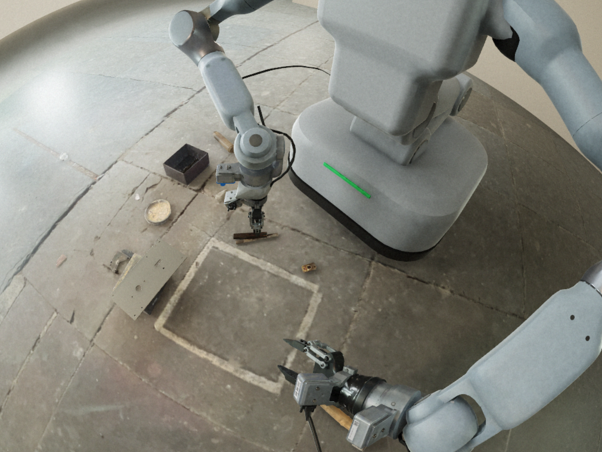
Question: Between the dark open box at (178, 161) and point (346, 27), what's the distance?
Answer: I get 79.7cm.

Question: what depth is the flat metal plate at (173, 255) at
Answer: Approximately 73.8cm.

Question: I'm trying to tell which is farther from the camera, the dark open box at (178, 161) or point (230, 87).
Answer: The dark open box at (178, 161) is more distant.

Question: how far between the flat metal plate at (173, 255) and point (230, 87)
Answer: Straight line: 45.7cm.

Question: distance from camera to point (332, 145)?
Answer: Maybe 76.4cm.

Question: What's the camera's distance to point (415, 192)?
Answer: Somewhere near 68.7cm.

